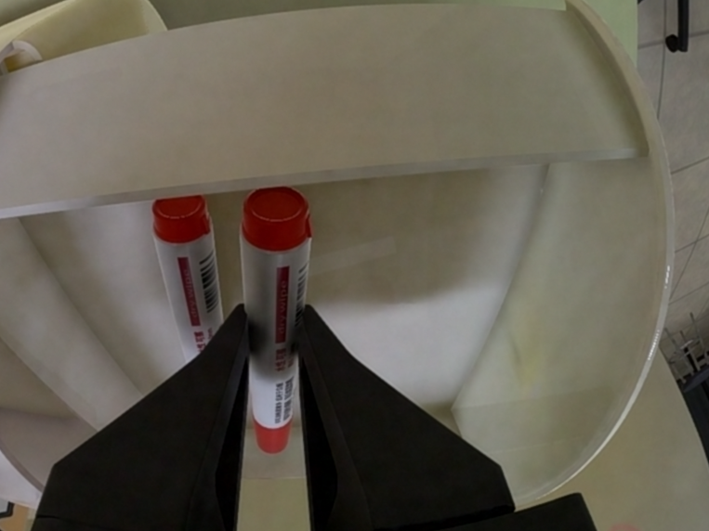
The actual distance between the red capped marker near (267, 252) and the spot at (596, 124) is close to 7.0 centimetres.
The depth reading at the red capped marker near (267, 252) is 8.2 centimetres.
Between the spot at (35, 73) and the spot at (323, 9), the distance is 6.8 centimetres.
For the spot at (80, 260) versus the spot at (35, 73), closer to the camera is the spot at (35, 73).
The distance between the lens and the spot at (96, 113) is 6.3 centimetres.
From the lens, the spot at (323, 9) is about 7.4 centimetres away.
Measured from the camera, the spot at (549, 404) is 11.8 centimetres away.
